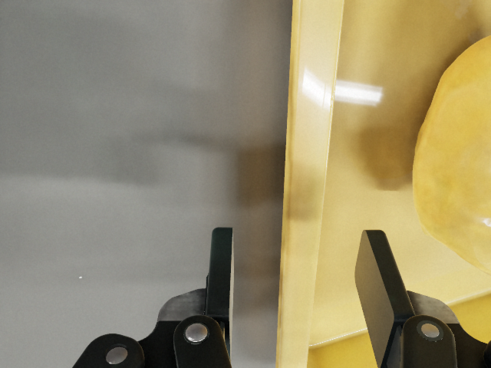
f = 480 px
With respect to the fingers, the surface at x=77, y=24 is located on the left.
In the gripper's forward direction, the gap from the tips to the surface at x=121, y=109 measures 1.2 inches.
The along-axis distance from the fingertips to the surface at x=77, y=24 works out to 1.1 inches.
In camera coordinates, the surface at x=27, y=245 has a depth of 7.1 inches.
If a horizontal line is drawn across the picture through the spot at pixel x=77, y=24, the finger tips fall below it.
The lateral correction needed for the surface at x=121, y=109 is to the left.
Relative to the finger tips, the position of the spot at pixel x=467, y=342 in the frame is lower.
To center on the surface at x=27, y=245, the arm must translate left.
